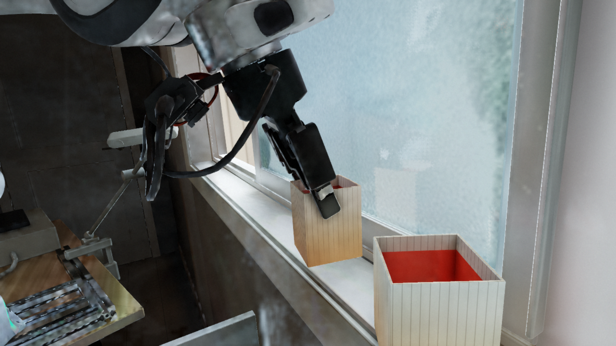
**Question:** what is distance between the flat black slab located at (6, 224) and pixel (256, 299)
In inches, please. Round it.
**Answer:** 44 in

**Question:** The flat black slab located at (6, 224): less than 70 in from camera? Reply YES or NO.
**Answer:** YES

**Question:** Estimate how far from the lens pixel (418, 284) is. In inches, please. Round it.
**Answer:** 8 in

